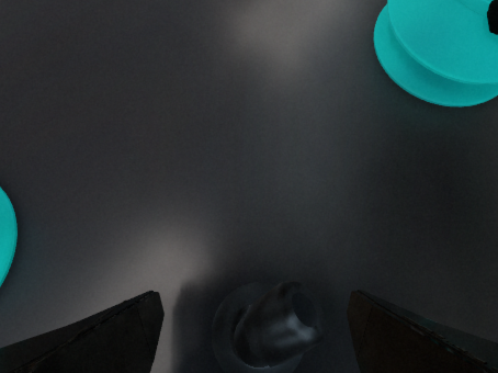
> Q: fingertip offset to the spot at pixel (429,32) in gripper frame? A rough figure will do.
Go 0.06 m right, 0.06 m up and 0.06 m forward.
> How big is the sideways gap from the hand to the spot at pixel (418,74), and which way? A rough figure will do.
From here, 0.07 m right.
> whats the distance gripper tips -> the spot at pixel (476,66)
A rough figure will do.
That's about 0.11 m.
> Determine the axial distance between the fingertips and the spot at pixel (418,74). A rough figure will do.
Roughly 0.07 m ahead of the tips.
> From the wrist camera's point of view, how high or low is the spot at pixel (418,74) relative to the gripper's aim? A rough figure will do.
Looks like 0.04 m up.
